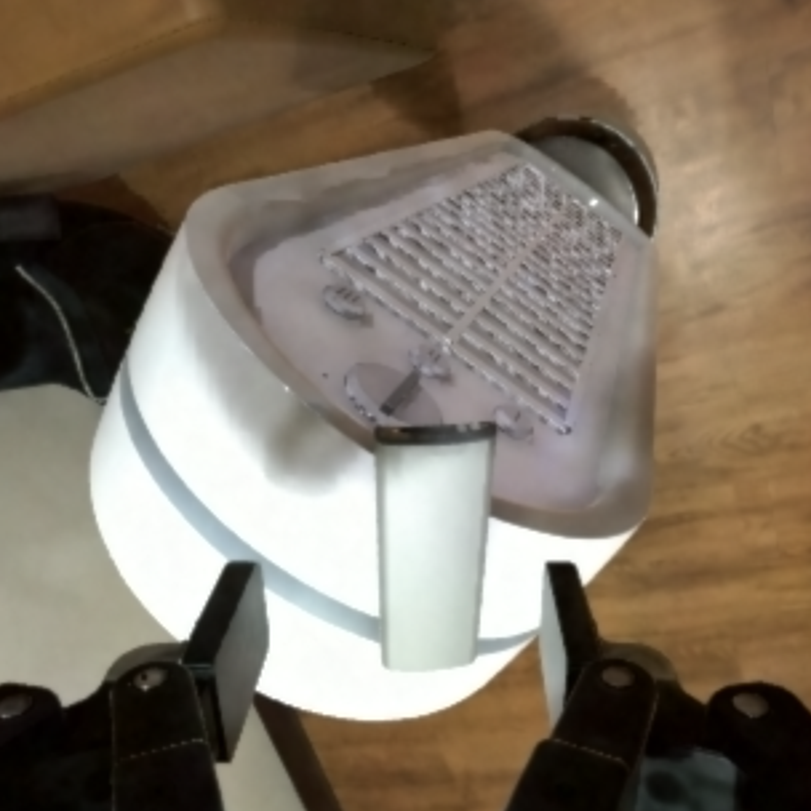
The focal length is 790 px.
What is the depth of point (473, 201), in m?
0.544
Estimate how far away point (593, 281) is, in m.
0.568
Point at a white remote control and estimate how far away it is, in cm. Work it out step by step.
Position in the image: (422, 596)
Endpoints: (376, 546), (484, 546)
Size in the image = 484 - 376 = 108 px
True size ~ 3.0 cm
Depth = focal length * true size / size in the image = 790 * 3.0 / 108 = 21.9 cm
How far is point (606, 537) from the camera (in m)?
0.261
